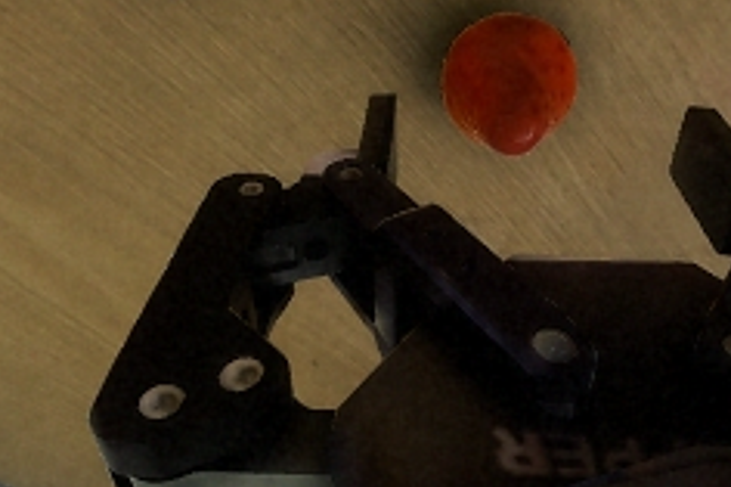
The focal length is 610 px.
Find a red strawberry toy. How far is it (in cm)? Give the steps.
Location: (481, 85)
Edge pixels: (458, 129), (557, 31)
Apparent size = sqrt((557 - 458)**2 + (129 - 31)**2) = 139 px
Actual size ~ 4.2 cm
Depth = focal length * actual size / apparent size = 610 * 4.2 / 139 = 18.4 cm
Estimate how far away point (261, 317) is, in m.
0.117
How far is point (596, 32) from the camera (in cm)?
20.5
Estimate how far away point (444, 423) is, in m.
0.076
